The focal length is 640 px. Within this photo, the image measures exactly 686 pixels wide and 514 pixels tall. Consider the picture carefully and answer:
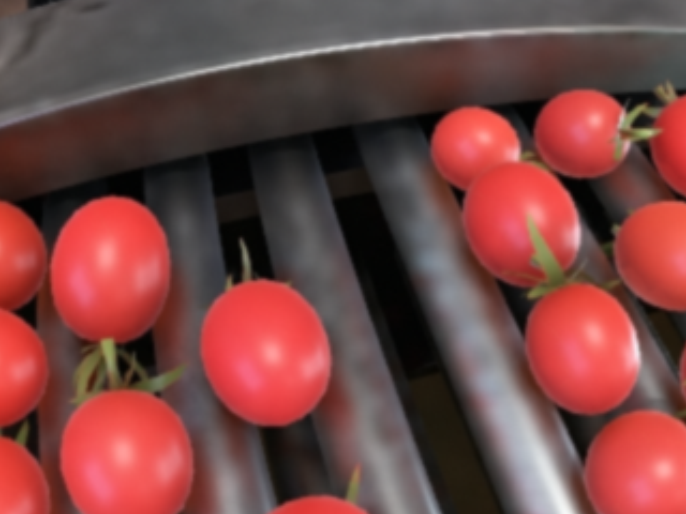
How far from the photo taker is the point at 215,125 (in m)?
0.158

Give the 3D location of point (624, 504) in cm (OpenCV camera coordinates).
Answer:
(4.8, 4.3, 9.7)

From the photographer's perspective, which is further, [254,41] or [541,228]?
[254,41]

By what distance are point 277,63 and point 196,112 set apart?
2.3 centimetres

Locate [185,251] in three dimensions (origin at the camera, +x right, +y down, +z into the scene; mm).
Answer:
(-38, -2, 152)

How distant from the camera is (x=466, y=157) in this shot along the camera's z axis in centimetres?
15.5

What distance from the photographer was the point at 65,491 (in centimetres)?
11.5

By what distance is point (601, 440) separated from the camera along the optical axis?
108mm

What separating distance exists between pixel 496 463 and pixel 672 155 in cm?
9.6

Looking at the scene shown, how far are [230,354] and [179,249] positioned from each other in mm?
46

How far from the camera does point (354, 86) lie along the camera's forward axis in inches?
6.29

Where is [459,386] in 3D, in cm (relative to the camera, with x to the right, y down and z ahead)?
(2.5, 2.8, 13.4)

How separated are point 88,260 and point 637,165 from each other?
0.145 meters

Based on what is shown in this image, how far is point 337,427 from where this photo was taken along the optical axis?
4.89 inches

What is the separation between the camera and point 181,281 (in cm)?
14.6

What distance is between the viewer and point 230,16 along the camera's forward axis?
16.1cm

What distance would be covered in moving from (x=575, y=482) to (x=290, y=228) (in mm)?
88

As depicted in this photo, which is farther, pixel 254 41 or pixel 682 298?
pixel 254 41

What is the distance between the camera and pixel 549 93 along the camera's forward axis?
0.175m

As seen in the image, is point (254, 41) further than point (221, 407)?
Yes

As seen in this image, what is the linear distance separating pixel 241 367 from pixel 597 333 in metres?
0.067
